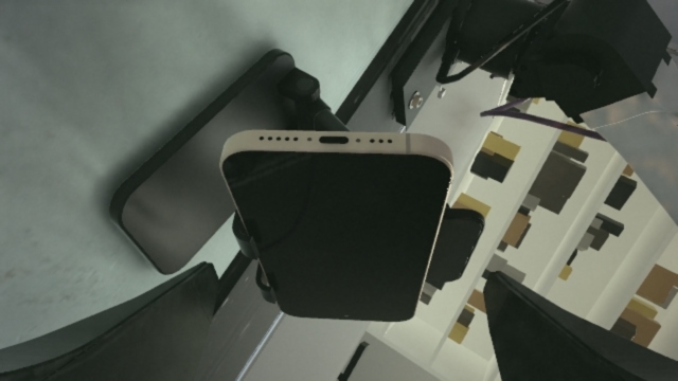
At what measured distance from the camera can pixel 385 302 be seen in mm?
228

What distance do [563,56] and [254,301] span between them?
28.5 cm

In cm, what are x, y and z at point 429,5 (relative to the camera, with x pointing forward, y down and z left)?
(36.5, -14.3, -7.0)

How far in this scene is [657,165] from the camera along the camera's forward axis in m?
0.372

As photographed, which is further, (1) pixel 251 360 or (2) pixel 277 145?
(1) pixel 251 360

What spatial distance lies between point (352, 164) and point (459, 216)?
0.059m

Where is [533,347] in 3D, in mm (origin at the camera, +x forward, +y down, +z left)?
(108, 36, -45)

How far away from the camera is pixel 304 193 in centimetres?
15.2

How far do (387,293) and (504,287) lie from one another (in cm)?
9.8

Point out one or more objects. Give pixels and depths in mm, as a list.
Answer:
- gold edged phone (356, 257): 189 mm

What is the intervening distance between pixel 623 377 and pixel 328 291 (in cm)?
15.7

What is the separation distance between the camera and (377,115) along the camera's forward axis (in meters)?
0.386

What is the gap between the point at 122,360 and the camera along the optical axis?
95 millimetres

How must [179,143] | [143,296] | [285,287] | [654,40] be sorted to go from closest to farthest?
[143,296]
[179,143]
[285,287]
[654,40]

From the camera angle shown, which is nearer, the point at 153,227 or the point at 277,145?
the point at 277,145

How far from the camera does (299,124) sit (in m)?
0.251

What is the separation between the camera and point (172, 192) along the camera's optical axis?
20.4 cm

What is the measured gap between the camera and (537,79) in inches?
14.13
